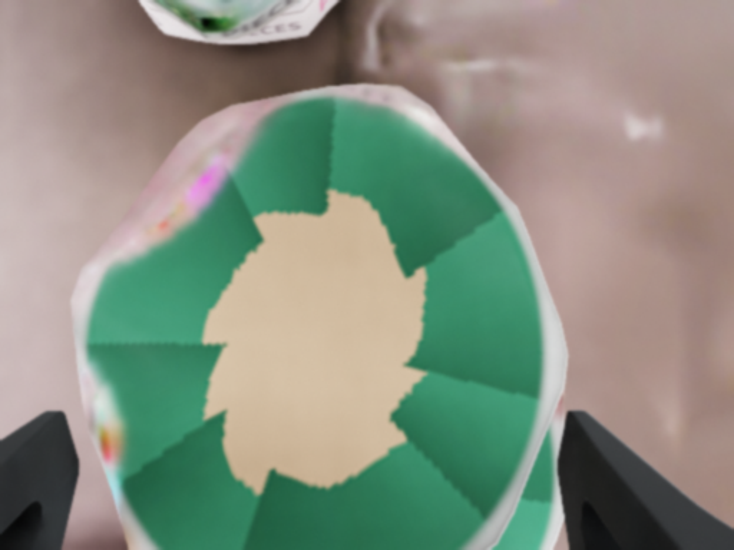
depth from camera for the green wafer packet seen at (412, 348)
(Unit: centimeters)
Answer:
12.6 cm.
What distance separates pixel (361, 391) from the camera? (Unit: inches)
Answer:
4.9 in.
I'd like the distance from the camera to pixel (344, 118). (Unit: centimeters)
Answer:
13.0 cm.
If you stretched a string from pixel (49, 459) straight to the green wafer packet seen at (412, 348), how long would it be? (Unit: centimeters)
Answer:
6.1 cm.
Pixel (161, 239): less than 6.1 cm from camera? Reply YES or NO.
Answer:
NO.
